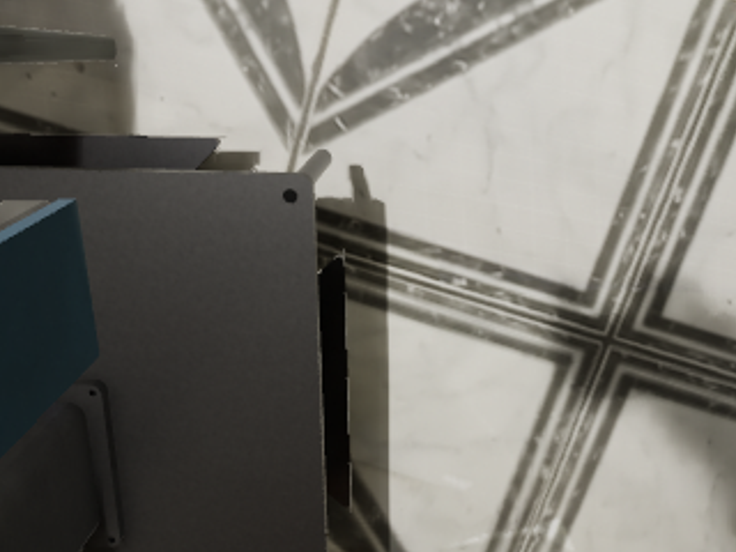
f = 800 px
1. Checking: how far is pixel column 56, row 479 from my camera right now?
0.735 m
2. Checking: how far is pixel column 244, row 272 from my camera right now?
0.725 m
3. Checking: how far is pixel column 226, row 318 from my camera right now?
0.744 m
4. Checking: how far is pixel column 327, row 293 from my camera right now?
0.890 m
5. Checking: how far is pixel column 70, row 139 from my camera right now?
0.865 m
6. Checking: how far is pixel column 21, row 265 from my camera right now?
0.086 m
